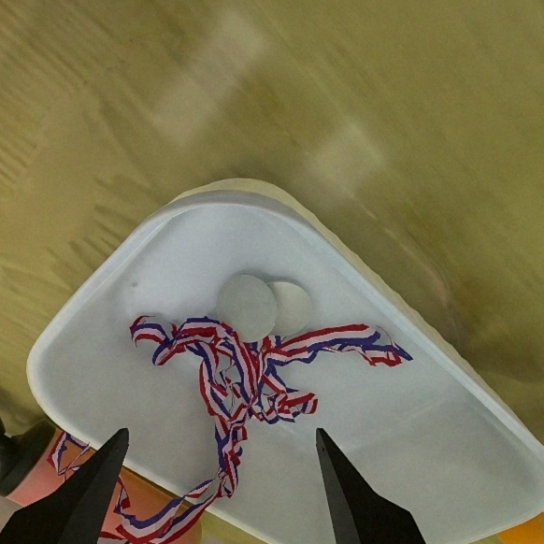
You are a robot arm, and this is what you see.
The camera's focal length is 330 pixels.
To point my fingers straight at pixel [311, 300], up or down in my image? Up
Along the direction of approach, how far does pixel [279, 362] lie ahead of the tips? Around 3.5 inches
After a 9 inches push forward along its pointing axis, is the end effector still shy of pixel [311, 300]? Nope
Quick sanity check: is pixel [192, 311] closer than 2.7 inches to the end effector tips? Nope
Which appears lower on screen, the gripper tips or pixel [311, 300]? The gripper tips
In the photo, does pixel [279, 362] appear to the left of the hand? Nope
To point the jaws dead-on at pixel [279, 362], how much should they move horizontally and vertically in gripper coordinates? 1.1 inches to the right and 0.9 inches down
